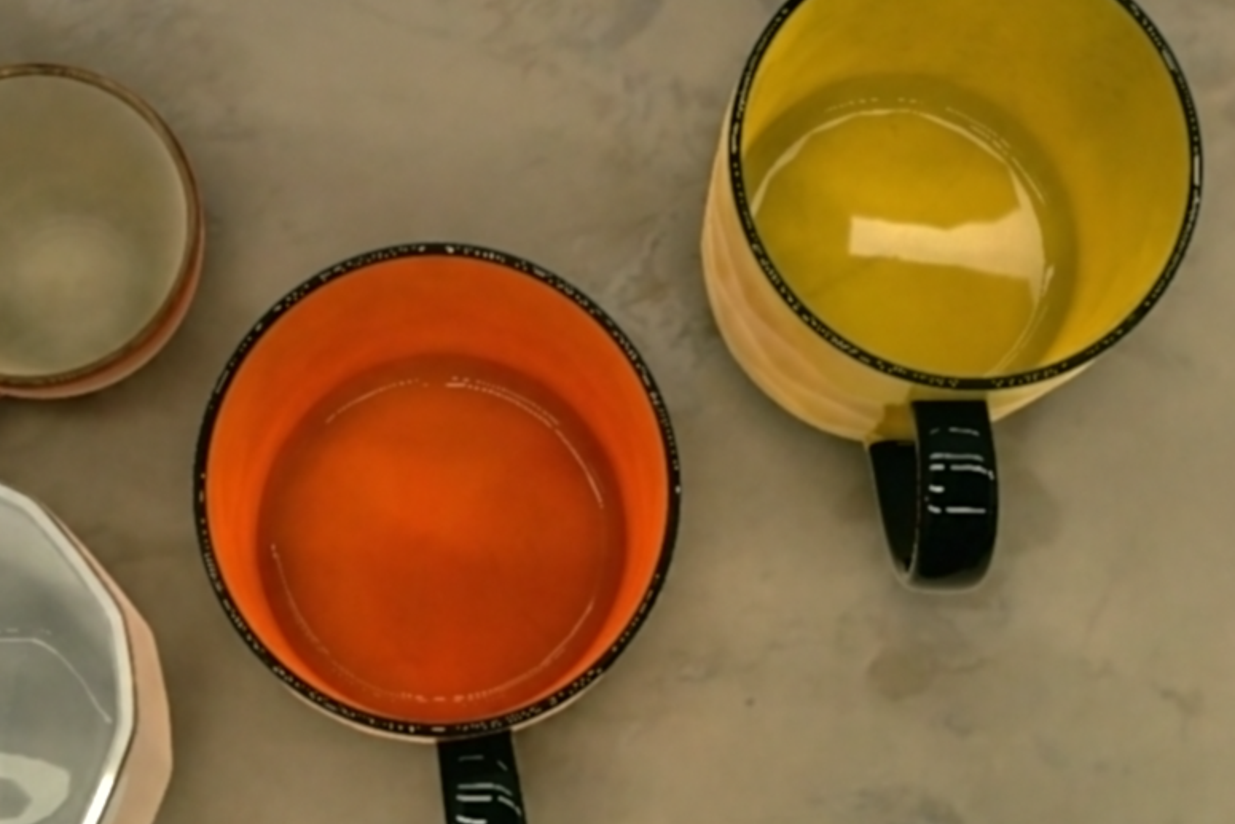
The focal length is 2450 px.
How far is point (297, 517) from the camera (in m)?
0.518
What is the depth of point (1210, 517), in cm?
53.2
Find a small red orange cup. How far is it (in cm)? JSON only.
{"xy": [31, 166], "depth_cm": 51.6}
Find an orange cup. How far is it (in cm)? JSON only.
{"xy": [413, 549], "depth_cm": 51.7}
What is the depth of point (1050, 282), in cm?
53.0
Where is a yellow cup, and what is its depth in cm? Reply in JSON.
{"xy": [1001, 145], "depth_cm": 53.5}
